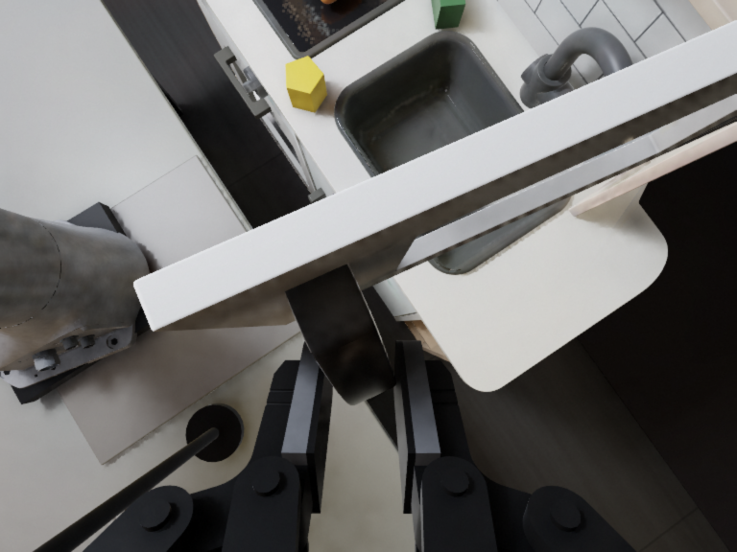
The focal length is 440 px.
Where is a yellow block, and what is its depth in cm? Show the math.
Location: (301, 93)
Edge pixels: (288, 91), (325, 79)
Span in pixels = √((325 − 288)² + (91 − 79)²) = 39 px
Actual span ≈ 4.0 cm
Depth = focal length × actual span ÷ span in pixels = 440 × 4.0 ÷ 39 = 45.1 cm
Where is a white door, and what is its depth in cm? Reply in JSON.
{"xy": [665, 88], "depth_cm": 7.0}
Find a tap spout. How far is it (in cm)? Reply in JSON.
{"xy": [571, 48], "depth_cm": 38.2}
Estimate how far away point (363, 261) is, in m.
0.092
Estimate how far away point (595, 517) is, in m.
0.076
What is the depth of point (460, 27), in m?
0.491
